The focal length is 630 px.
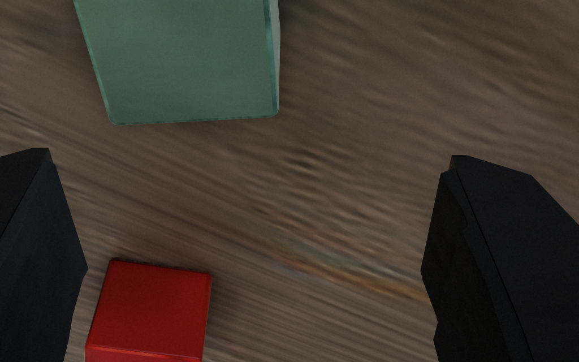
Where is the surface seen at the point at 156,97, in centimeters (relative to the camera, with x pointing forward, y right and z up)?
(10.6, -2.2, 1.4)

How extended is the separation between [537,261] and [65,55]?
0.105 m

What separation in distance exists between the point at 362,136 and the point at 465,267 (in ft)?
0.261

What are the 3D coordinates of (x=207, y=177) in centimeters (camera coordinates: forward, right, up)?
(15.7, -2.1, 0.1)

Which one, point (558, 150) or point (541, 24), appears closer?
point (541, 24)

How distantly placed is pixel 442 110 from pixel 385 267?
55 mm

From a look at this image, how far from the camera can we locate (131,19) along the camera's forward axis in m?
0.097

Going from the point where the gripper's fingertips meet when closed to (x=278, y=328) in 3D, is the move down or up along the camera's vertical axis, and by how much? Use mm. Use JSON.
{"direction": "down", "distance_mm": 43}

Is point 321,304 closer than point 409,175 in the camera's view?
No

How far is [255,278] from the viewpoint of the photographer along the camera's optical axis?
0.599 feet

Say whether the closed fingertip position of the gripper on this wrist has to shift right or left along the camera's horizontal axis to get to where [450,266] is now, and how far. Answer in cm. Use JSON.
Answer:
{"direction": "right", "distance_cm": 2.6}

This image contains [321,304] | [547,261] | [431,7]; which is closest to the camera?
[547,261]

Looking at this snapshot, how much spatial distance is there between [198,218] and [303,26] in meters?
0.061

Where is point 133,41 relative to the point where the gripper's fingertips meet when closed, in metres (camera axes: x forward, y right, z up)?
(0.007, -0.019, 0.026)

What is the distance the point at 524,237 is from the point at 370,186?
0.289 ft

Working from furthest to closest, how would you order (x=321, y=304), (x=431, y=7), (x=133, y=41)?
(x=321, y=304) > (x=431, y=7) > (x=133, y=41)

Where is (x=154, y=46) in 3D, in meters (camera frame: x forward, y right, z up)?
(0.100, -0.021, 0.021)

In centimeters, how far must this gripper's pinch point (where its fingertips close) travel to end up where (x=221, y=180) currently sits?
6.6

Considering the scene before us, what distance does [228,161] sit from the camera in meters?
0.153

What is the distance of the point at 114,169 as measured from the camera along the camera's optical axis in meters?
0.155

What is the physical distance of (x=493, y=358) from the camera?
0.204 feet

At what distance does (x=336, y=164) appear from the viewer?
154 mm

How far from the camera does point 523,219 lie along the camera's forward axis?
0.074 meters

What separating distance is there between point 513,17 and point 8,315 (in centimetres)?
10.8

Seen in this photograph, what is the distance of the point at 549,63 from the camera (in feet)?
0.445

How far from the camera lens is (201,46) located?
0.327ft

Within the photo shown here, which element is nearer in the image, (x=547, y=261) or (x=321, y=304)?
(x=547, y=261)
